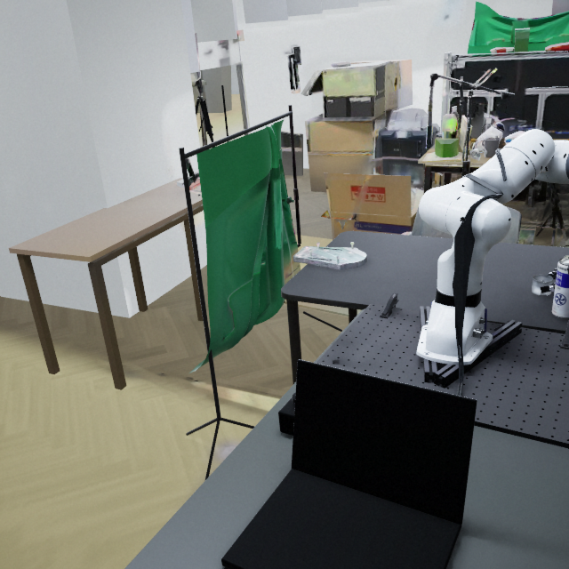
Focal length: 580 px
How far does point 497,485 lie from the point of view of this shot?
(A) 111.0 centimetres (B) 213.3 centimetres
(A) 111.0 centimetres

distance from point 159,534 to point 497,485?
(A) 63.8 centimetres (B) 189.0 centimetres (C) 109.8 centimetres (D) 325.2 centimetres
(A) 63.8 centimetres

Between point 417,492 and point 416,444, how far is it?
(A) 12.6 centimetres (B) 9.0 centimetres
(B) 9.0 centimetres

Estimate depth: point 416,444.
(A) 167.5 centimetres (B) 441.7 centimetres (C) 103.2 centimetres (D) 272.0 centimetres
(C) 103.2 centimetres

